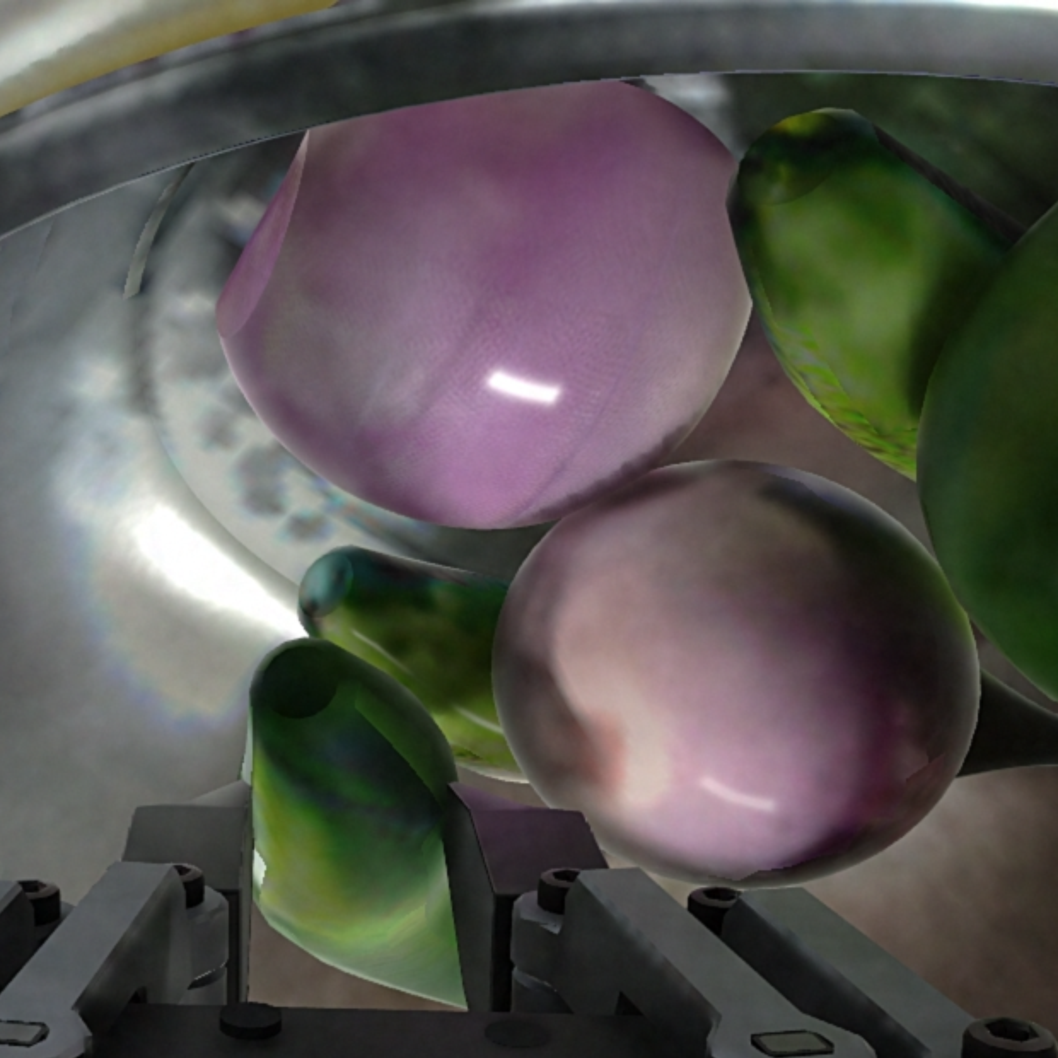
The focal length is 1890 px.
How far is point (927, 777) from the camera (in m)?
0.313
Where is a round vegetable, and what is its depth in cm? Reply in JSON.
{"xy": [712, 599], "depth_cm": 29.6}
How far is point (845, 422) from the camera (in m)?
0.281
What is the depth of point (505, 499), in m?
0.308
